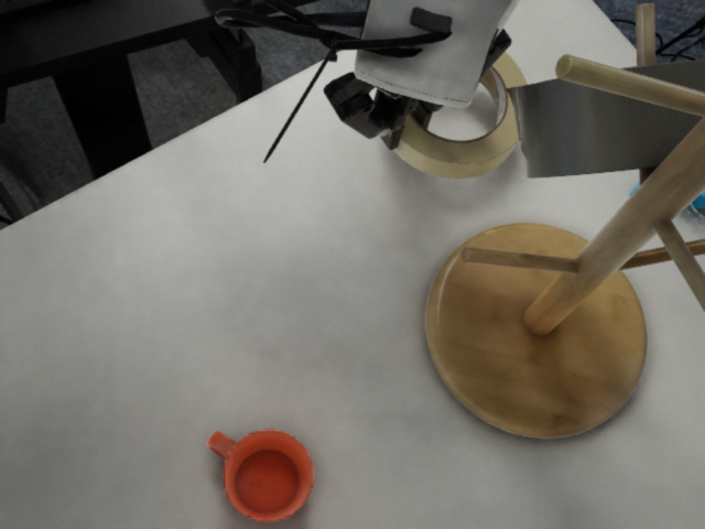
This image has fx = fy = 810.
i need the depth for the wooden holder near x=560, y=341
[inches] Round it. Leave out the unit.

23

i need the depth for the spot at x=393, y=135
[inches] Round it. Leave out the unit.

23

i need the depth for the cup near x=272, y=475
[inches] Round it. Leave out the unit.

22

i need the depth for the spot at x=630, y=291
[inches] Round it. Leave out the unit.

24

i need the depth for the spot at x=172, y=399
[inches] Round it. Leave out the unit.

22

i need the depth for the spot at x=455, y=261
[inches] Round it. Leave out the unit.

24

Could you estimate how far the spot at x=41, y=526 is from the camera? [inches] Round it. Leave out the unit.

21

